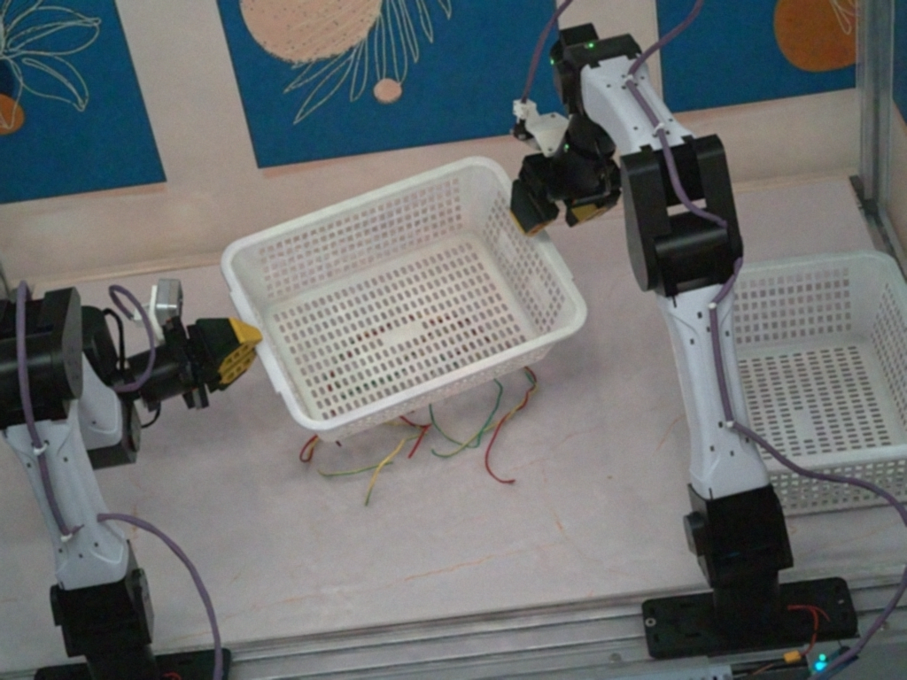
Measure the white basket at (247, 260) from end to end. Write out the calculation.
Actual span ≈ 35.5 cm
Edges: (256, 352), (549, 236)
Span in the image = sqrt((549 - 256)^2 + (352 - 236)^2) = 315 px
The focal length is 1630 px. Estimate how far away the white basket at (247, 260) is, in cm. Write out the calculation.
Distance = focal length * actual span / span in the image = 1630 * 35.5 / 315 = 183.7 cm
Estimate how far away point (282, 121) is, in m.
2.132
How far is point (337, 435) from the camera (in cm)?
177.8
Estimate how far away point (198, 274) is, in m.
2.223
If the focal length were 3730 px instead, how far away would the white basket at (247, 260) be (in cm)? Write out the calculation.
Distance = focal length * actual span / span in the image = 3730 * 35.5 / 315 = 420.4 cm
